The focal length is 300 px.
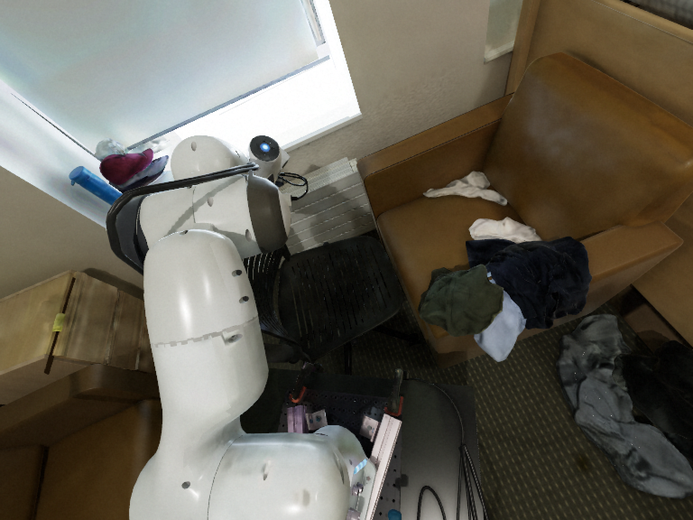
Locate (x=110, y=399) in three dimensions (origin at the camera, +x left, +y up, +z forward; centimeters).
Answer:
(94.1, -55.6, 118.6)

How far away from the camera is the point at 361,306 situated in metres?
1.152

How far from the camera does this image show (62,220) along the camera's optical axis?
49.33 inches

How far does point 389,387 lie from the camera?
730 millimetres

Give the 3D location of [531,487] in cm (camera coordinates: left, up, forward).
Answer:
(-69.6, -85.2, 111.6)

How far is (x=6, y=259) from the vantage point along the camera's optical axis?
132.9cm

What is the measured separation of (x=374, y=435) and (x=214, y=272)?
55.3 centimetres

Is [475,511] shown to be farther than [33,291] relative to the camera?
No

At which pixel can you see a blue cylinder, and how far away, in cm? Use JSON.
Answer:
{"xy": [100, 190], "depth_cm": 127.0}

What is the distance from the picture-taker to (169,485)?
0.979 feet

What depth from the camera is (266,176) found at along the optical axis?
74.4 centimetres

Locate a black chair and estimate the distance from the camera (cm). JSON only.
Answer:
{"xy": [345, 309], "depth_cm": 117.9}

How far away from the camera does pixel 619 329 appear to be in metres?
1.275

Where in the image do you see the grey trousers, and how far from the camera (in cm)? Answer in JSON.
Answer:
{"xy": [635, 465], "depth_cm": 103.0}

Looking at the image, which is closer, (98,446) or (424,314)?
(424,314)

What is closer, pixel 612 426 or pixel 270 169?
pixel 270 169

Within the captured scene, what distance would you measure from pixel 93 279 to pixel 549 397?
209.6cm

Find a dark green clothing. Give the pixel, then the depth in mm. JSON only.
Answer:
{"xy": [451, 302], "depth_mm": 790}

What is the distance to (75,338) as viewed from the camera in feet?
4.063

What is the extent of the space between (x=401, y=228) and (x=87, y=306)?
144.4 centimetres

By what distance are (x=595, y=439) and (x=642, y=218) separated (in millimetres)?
859
